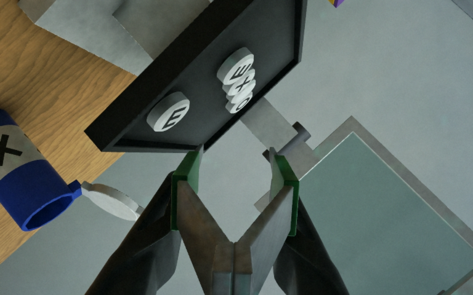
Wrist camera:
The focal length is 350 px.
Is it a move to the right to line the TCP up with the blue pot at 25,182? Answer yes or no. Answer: No.
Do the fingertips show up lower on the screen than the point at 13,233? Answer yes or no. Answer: No.
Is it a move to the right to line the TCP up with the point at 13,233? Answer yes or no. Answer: No.
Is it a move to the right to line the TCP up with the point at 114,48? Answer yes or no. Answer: No.
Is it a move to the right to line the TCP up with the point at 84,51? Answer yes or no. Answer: No.
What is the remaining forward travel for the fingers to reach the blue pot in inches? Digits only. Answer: 1.5
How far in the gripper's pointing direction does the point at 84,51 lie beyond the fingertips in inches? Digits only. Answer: 3.8
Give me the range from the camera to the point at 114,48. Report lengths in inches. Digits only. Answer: 6.9
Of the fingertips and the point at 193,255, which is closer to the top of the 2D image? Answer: The fingertips.
